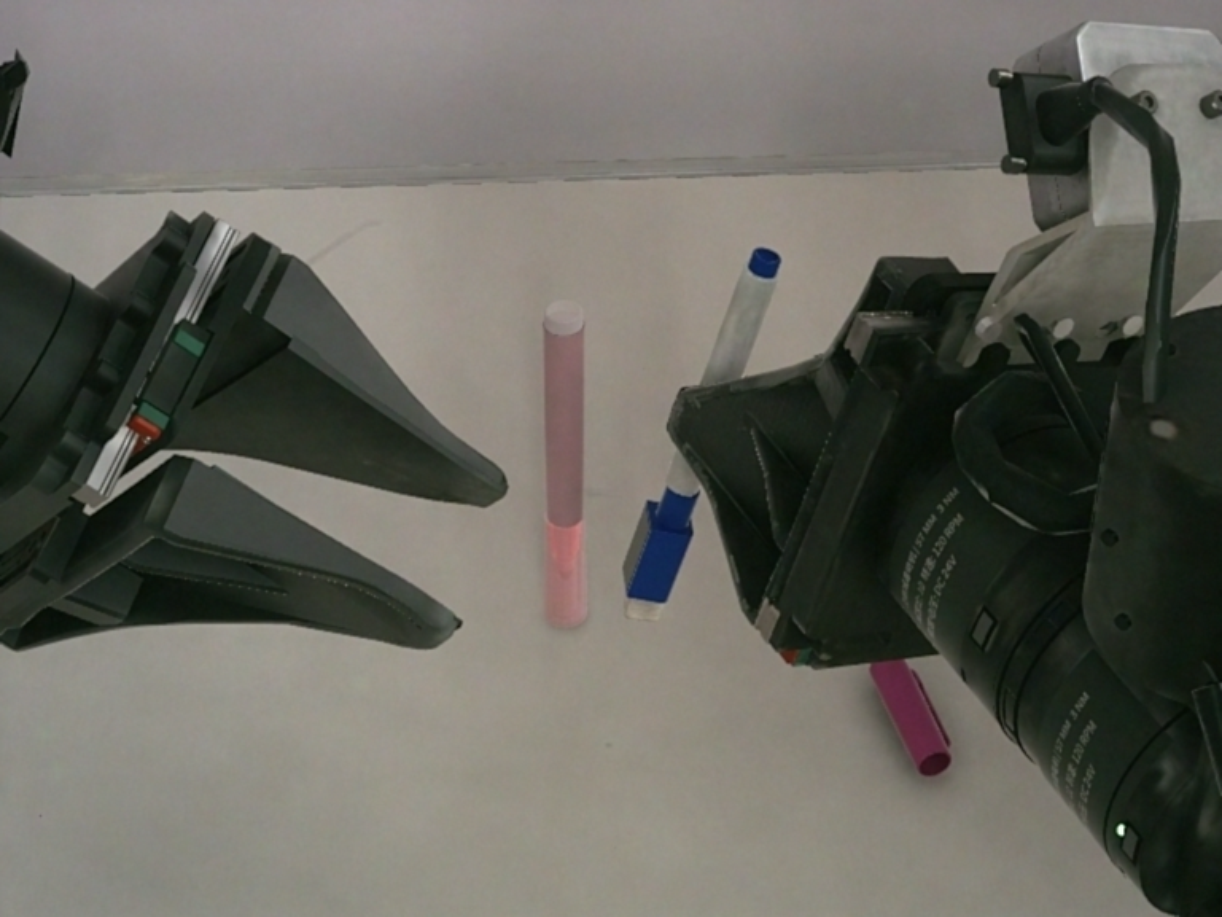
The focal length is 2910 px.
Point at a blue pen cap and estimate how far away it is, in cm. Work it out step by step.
Pixel: (669, 530)
Edges: (631, 542), (684, 561)
Span in pixels = sqrt((684 - 631)^2 + (561 - 542)^2) = 56 px
True span: about 1.5 cm
Distance from the camera = focal length * true span / span in pixels = 2910 * 1.5 / 56 = 77.9 cm
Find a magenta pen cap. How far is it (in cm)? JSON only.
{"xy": [928, 736], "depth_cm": 85.2}
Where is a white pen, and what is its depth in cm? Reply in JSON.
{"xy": [734, 338], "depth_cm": 72.0}
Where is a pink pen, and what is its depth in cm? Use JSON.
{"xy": [560, 338], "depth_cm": 82.8}
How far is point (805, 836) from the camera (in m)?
0.837
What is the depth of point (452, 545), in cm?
93.1
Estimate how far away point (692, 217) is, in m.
1.068
